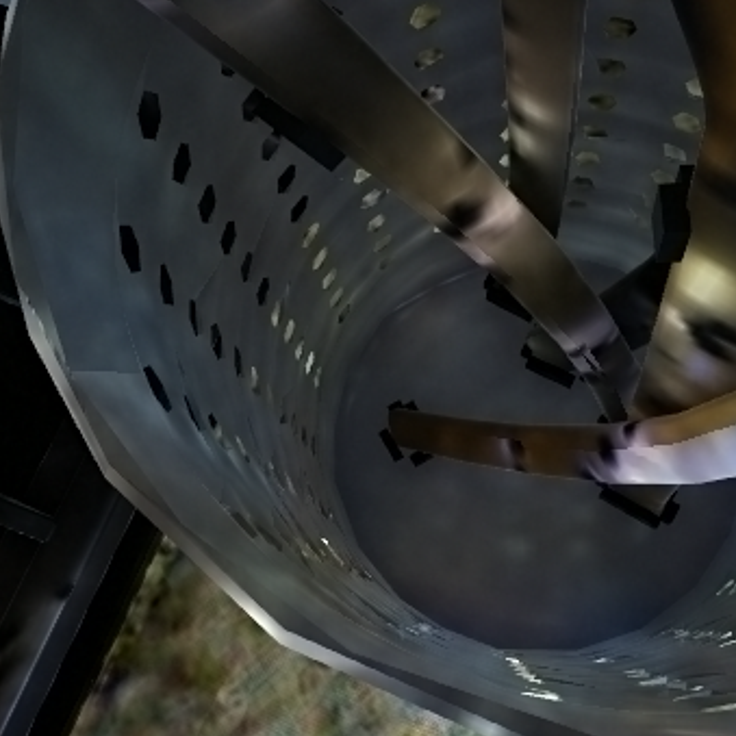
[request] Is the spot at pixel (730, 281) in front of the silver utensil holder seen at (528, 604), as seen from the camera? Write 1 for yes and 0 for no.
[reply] 1
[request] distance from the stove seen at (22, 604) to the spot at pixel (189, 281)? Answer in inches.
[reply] ~5.7 inches
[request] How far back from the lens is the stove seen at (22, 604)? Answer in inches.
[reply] ~8.8 inches
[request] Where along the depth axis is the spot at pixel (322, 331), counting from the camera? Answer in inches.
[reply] ~8.2 inches
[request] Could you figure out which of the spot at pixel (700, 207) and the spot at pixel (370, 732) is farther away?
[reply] The spot at pixel (370, 732)
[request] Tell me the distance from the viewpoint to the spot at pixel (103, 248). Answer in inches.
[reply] ~3.6 inches
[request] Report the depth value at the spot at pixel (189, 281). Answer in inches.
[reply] ~4.8 inches
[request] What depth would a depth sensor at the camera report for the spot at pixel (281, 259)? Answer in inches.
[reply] ~6.6 inches
